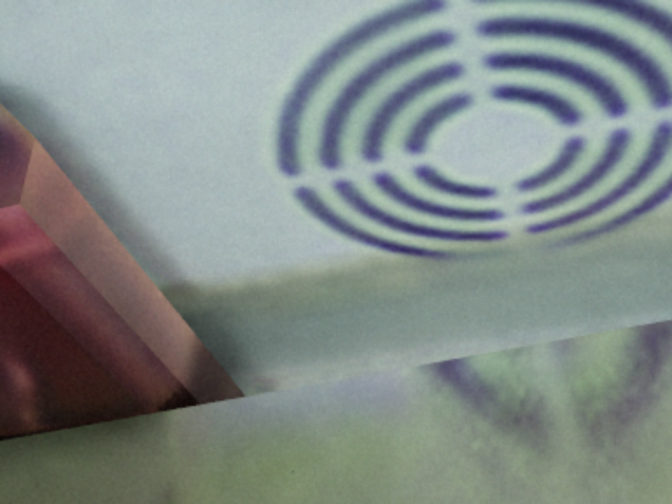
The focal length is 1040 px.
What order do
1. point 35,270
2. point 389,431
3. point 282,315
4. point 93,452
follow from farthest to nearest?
point 282,315
point 93,452
point 389,431
point 35,270

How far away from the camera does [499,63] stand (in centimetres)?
19.8

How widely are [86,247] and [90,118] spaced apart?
26 mm

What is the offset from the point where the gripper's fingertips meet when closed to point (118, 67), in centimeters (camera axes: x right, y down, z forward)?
(4.6, -2.6, 0.2)

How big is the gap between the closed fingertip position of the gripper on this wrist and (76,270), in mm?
40

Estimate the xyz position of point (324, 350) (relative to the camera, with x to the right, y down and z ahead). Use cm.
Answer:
(-0.3, 2.9, 30.0)

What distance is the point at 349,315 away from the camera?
0.282m

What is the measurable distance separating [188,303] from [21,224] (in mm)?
90

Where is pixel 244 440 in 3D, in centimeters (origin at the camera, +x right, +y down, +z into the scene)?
(-2.0, 4.2, 22.9)

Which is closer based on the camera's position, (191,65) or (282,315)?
(191,65)

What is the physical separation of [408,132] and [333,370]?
0.374 ft

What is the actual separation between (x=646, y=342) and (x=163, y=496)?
0.355ft

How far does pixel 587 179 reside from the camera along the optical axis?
0.229 meters

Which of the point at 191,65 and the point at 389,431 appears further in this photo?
the point at 389,431

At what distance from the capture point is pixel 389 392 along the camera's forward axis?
22.4 centimetres

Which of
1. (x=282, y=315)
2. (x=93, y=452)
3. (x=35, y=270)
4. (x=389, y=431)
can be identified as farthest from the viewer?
(x=282, y=315)

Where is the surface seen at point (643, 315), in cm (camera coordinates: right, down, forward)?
(8.3, 1.7, 28.2)

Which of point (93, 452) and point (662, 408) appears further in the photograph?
point (93, 452)

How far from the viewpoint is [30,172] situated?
0.633 feet

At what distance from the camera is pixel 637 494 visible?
19.6 cm

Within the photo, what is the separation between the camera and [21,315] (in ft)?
0.675

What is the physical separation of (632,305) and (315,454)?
4.10 inches

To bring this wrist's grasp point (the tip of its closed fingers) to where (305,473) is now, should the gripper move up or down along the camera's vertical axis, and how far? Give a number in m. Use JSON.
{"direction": "down", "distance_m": 0.057}

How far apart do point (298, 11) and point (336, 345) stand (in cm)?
13.1

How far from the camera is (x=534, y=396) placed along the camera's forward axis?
0.213 meters

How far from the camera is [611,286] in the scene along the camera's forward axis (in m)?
0.269
